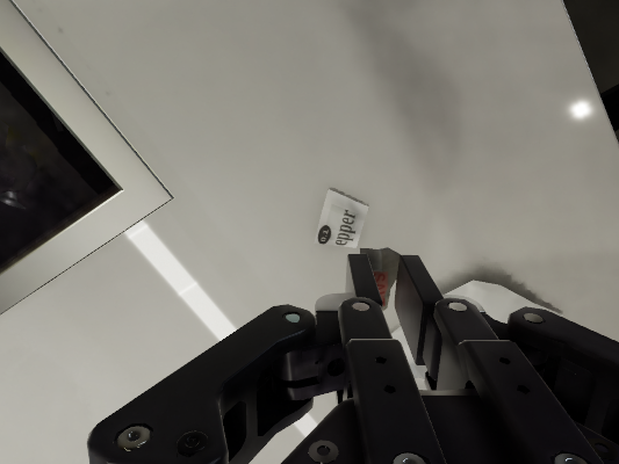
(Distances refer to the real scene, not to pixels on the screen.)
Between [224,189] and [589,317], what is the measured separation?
0.724 ft

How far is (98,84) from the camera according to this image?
8.39 inches

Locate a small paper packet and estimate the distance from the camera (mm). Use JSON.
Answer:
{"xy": [338, 217], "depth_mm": 238}

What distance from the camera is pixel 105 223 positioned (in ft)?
0.77

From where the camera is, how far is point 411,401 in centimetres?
8.4

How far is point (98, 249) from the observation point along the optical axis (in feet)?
0.79

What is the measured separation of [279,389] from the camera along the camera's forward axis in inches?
4.77

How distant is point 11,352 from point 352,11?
244 millimetres

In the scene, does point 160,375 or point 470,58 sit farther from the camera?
point 160,375

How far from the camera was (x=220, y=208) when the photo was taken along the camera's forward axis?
23.6 centimetres

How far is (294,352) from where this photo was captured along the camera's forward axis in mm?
116

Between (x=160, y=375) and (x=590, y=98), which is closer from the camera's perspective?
(x=590, y=98)

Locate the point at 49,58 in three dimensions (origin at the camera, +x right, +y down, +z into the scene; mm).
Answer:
(-111, -74, 207)

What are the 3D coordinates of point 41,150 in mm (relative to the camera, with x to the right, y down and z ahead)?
(-321, -98, 583)

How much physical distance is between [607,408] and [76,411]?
26.8cm

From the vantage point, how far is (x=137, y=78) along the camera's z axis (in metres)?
0.21

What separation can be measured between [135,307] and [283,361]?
160 millimetres

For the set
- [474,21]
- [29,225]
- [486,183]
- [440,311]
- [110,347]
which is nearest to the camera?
[440,311]
